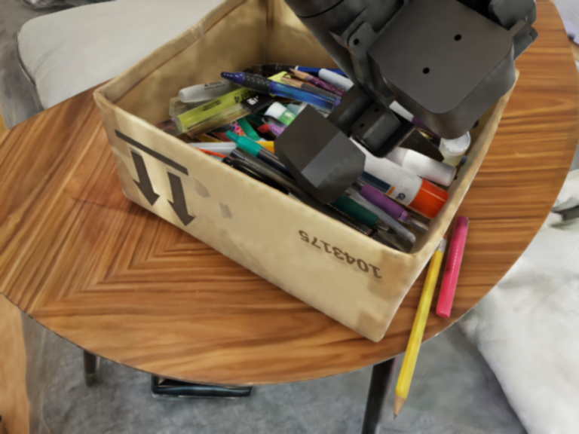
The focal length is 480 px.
**Quick one: depth of the surface at (211, 218) (centimeters)? Number only.**
32.4

**The surface at (203, 181) or the blue pen at (257, 81), farther from camera?**
blue pen at (257, 81)

**What's the depth of the pink stick at (447, 294) in this frame (centimeters)? Number only.**
34.0

**Tell me how far into the scene the surface at (219, 162) sits, measured from the camera. Use centimeters. Number only.**
27.5

